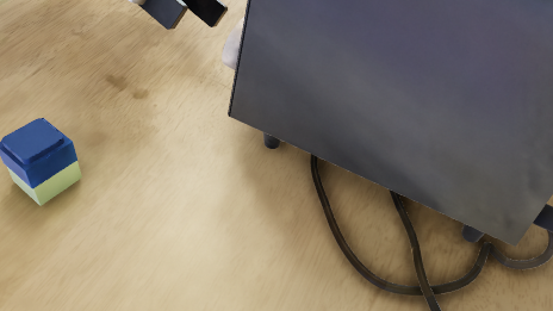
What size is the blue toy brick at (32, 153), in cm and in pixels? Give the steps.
Physical span ≈ 4.0 cm
Opposite edges: (9, 168), (63, 134)
Span in the image = √((63 − 9)² + (168 − 134)²) = 64 px
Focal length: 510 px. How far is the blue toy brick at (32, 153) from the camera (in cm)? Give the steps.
Depth = focal length × physical span ÷ span in the image = 510 × 4.0 ÷ 64 = 31.9 cm
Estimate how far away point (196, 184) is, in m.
0.370
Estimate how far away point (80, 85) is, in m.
0.425
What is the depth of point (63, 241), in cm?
32.5
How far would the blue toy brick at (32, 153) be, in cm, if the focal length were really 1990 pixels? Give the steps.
Depth = focal length × physical span ÷ span in the image = 1990 × 4.0 ÷ 64 = 124.4 cm
